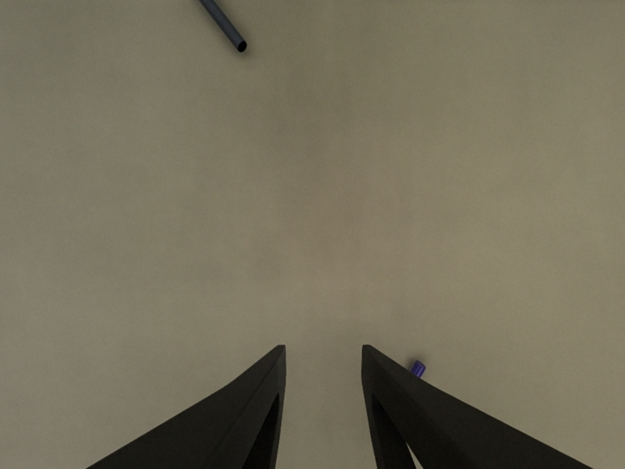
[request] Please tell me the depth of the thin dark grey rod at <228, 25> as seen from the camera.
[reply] 0.100 m
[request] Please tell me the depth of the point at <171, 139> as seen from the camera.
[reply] 0.114 m
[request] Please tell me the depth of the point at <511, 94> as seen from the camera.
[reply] 0.106 m
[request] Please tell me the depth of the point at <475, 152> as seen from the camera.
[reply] 0.110 m
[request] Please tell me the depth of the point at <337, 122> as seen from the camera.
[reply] 0.110 m
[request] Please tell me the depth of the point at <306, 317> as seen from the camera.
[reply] 0.126 m
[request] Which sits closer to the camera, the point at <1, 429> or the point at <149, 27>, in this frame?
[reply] the point at <149, 27>
